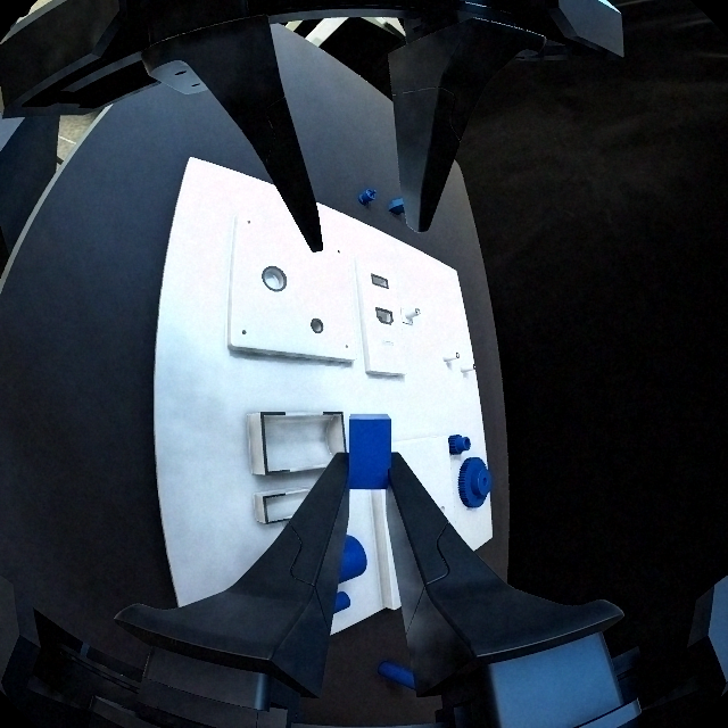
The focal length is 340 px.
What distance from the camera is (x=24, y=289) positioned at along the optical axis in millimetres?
123

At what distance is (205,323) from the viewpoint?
20.3 cm

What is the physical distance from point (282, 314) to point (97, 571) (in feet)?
0.698

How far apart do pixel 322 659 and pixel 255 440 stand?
152 mm

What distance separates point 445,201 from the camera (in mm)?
537

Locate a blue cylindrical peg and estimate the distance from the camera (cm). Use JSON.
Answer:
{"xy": [394, 673], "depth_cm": 21.3}

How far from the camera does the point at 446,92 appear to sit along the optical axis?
0.072 meters

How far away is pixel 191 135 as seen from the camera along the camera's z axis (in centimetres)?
22.1

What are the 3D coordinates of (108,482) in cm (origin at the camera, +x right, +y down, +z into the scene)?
(-14.4, 6.7, 14.4)

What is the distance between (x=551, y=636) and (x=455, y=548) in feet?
0.108

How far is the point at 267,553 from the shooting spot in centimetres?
6.2

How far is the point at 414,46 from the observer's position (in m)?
0.074

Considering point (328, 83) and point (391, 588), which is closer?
point (391, 588)

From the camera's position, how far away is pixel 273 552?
62 millimetres

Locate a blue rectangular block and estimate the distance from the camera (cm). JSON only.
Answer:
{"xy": [366, 440], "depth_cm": 9.4}

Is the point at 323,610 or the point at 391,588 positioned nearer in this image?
the point at 323,610

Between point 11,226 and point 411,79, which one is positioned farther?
point 11,226

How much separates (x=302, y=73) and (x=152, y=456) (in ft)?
1.666

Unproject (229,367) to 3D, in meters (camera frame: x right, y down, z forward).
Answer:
(-0.089, 0.003, 0.209)
